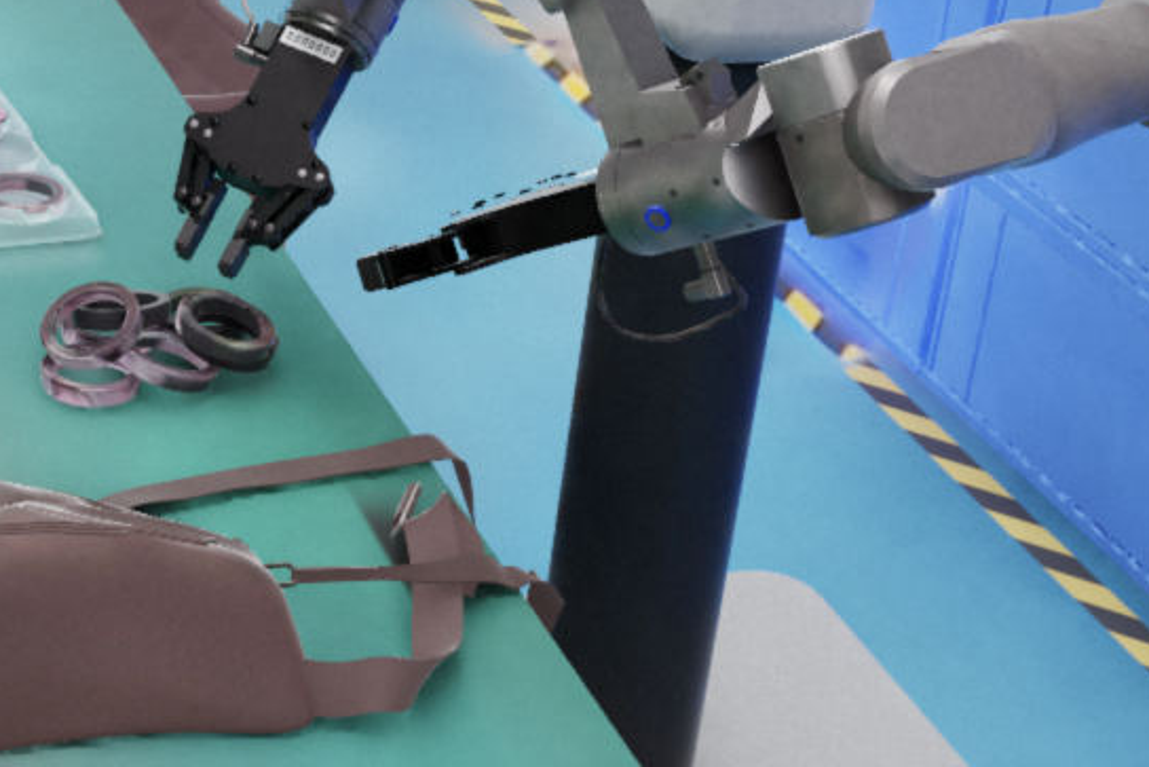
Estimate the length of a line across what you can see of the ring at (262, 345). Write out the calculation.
Physical span ≈ 5.5 cm
Edges: (177, 311), (272, 343)
Span in pixels = √((272 - 177)² + (343 - 311)²) = 100 px
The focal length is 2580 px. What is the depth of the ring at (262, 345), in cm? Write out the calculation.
Distance = focal length · physical span / span in pixels = 2580 · 5.5 / 100 = 141.9 cm
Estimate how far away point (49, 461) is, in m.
1.350
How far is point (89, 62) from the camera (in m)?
1.882
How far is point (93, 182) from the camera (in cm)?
168.5
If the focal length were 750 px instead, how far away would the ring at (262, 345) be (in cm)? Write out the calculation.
Distance = focal length · physical span / span in pixels = 750 · 5.5 / 100 = 41.2 cm
